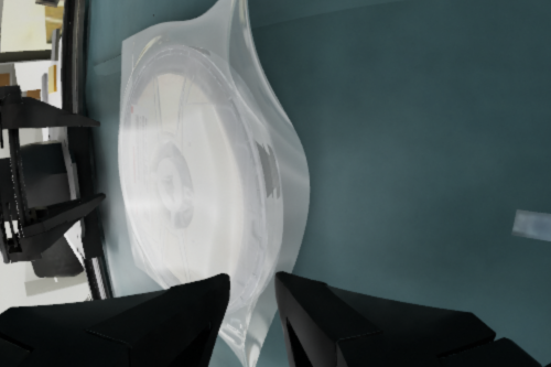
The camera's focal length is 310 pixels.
### What is the projected distance from the fingertips to the plastic bag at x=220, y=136 along the approach direction (centimetres)? Leave out the unit.
4.2

### Please give the horizontal and the vertical move that line up the jaws with the plastic bag. Report lengths in centimetres. Leave out the unit. Use signs: + is left and up.
(+1.4, +4.9)

### Fingers closer to point x=94, y=94 or point x=359, y=166?
point x=359, y=166

### What three-part shift, in the hand's frame, reaches point x=11, y=136 (centimetres)? Leave out the unit. Positive means left and up and forward.
(+19.6, +4.4, +10.0)

